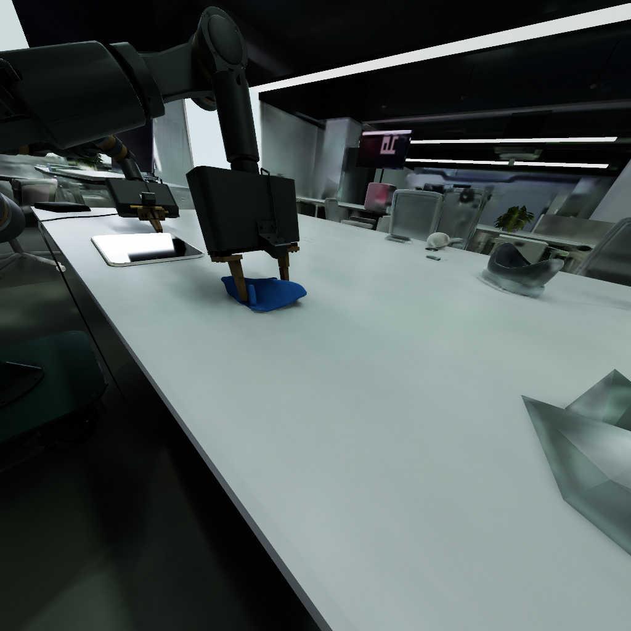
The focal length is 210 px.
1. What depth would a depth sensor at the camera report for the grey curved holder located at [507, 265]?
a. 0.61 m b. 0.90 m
a.
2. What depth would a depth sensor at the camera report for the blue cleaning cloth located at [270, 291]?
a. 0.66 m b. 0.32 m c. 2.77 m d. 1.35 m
b.
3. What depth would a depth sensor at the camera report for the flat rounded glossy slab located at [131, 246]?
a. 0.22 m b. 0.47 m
b.
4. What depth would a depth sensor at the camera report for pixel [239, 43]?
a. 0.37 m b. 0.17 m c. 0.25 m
c.
